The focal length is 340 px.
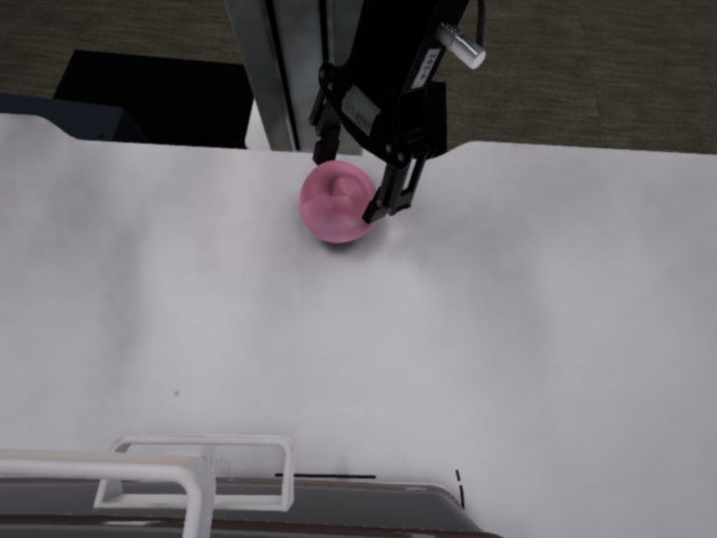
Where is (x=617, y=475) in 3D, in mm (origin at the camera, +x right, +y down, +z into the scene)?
(191, 152, 245)

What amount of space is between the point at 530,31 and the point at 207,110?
1376 millimetres

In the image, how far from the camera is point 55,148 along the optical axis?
0.318 meters

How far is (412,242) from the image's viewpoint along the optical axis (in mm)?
299

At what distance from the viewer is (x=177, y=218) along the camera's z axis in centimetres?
29.9

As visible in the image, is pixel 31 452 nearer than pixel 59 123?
Yes

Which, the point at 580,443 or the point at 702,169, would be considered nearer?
the point at 580,443

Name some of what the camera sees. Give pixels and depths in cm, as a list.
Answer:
- pink peach (334, 209): 25.4 cm

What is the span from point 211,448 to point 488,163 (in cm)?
33.9

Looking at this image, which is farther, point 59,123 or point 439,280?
point 59,123

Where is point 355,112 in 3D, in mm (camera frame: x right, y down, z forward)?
(-2, -97, 210)

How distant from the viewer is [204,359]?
0.262m

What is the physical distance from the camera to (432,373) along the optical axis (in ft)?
0.866

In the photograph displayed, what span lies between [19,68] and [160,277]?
1.671 m

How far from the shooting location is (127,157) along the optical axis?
0.317 m

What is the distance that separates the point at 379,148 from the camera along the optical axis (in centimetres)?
20.7

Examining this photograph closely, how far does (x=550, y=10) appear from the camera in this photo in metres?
1.475

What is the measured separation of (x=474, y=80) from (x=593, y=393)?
1.393m
